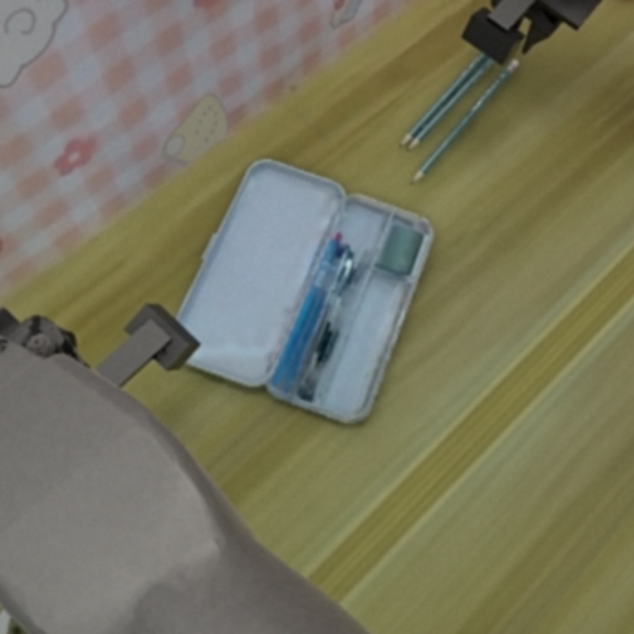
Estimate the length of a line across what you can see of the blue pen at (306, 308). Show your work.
Physical size ≈ 15.2 cm
Opposite edges: (274, 386), (339, 233)
Size in the image = sqrt((339 - 274)^2 + (386 - 233)^2) = 166 px
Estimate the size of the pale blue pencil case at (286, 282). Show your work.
Physical size ≈ 18.5 cm
Opposite edges: (205, 252), (400, 325)
Size in the image = sqrt((400 - 205)^2 + (325 - 252)^2) = 208 px
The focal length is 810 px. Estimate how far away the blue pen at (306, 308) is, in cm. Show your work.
Distance from the camera = focal length * physical size / size in the image = 810 * 15.2 / 166 = 74.2 cm
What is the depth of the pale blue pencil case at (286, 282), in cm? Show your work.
Distance from the camera = focal length * physical size / size in the image = 810 * 18.5 / 208 = 72.0 cm
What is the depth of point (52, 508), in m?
0.327
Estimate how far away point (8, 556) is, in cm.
31.8
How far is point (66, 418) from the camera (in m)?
0.348
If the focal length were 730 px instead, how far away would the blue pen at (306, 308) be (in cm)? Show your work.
Distance from the camera = focal length * physical size / size in the image = 730 * 15.2 / 166 = 66.8 cm
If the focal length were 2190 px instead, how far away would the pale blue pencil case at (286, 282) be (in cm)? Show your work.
Distance from the camera = focal length * physical size / size in the image = 2190 * 18.5 / 208 = 194.8 cm
